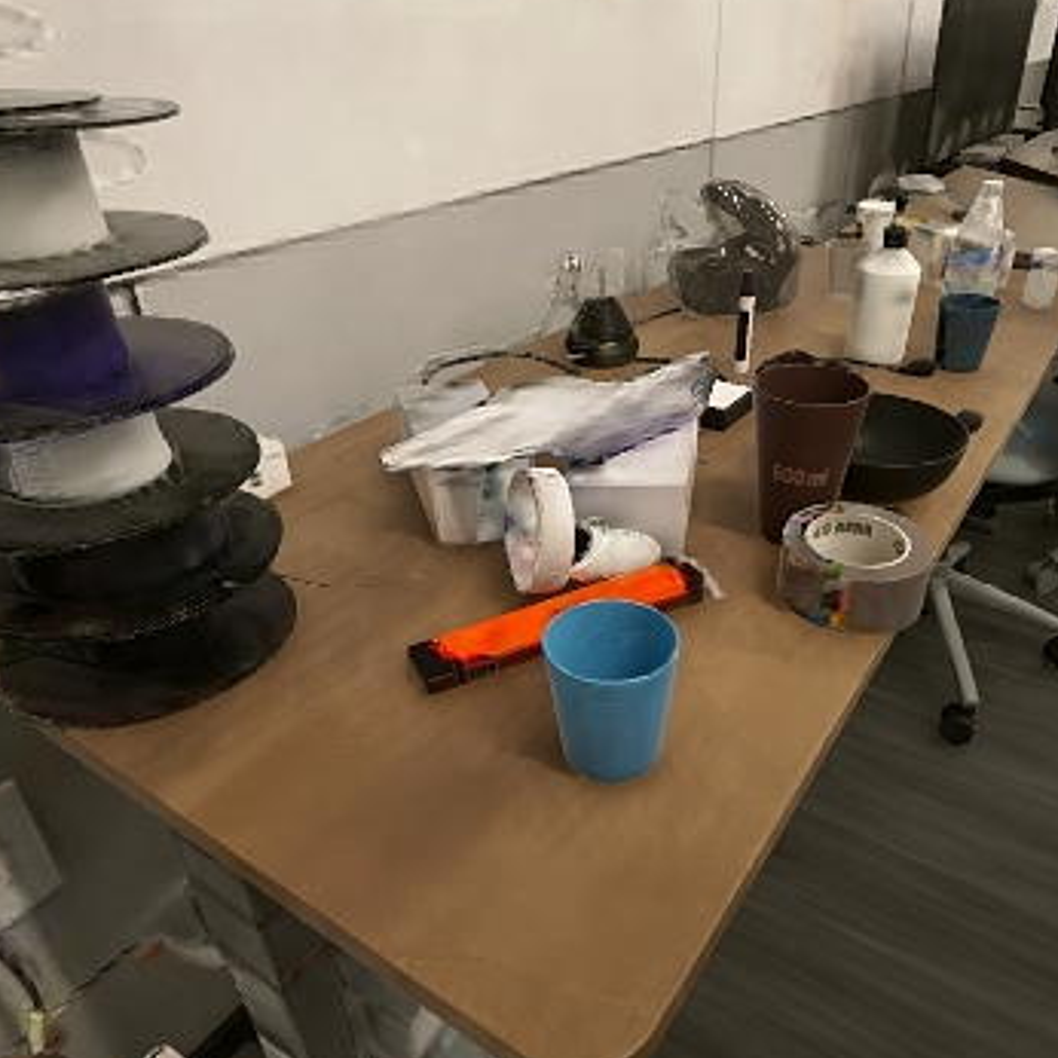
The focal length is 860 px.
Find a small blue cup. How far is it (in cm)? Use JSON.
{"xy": [619, 720], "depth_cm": 46.4}
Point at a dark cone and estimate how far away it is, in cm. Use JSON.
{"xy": [594, 340], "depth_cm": 106.3}
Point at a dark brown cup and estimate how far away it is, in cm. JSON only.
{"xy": [796, 441], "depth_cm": 65.1}
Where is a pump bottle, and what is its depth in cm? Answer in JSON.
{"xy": [879, 334], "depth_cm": 105.9}
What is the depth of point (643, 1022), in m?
0.382
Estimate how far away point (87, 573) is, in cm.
51.7
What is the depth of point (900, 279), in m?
1.022
